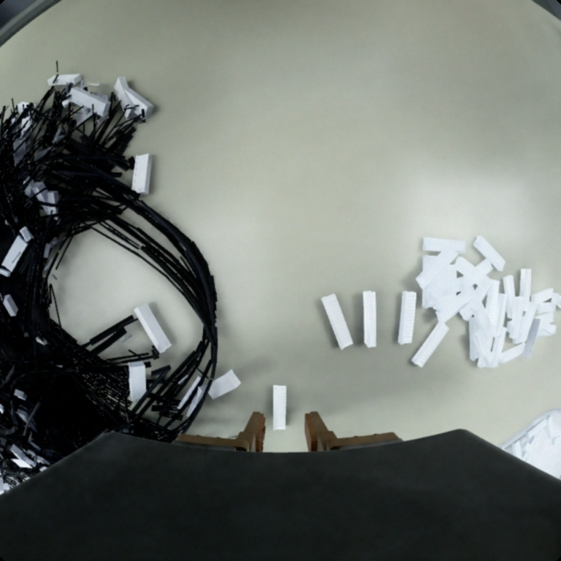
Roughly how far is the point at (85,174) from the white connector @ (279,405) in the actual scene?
Straight line: 18.4 cm.
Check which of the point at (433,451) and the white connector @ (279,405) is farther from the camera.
It's the white connector @ (279,405).
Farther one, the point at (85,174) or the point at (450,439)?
The point at (85,174).
